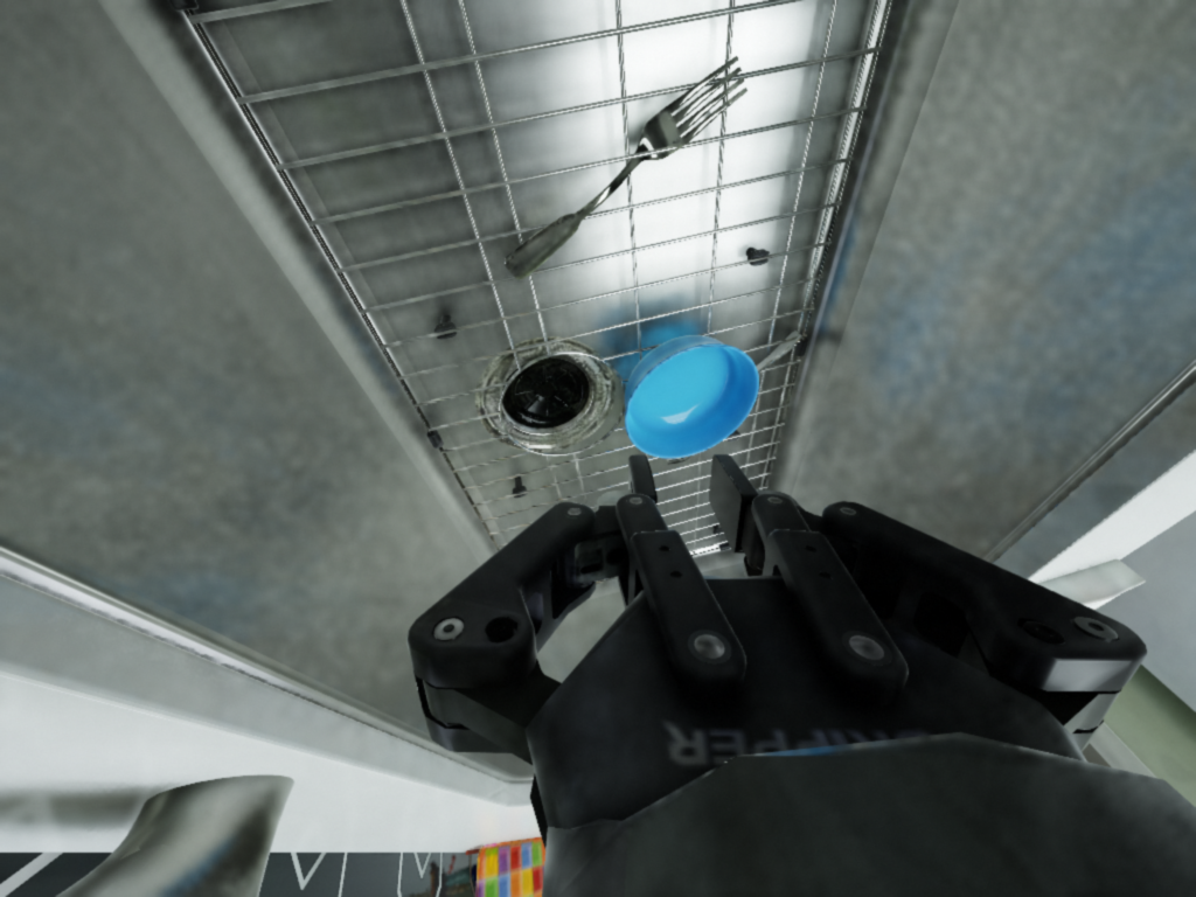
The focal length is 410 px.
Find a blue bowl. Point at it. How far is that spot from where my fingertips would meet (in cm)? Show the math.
Where the fingertips would meet: at (679, 476), depth ≈ 16.8 cm
Blue bowl: at (682, 411), depth ≈ 39.6 cm
Ahead = object depth - fingertip depth = 39.6 - 16.8 = 22.8 cm
Right of the fingertips ≈ 4.9 cm
Down from the fingertips ≈ -4.7 cm
Total distance = √(ahead² + right² + down²) = √(22.8² + 4.9² + (-4.7)²) = 23.8 cm
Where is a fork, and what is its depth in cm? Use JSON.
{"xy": [651, 138], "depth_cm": 24.6}
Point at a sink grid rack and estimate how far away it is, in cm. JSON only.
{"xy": [756, 255], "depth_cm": 31.0}
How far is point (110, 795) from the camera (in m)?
0.17
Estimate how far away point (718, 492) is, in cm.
15.4
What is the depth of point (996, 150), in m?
0.22
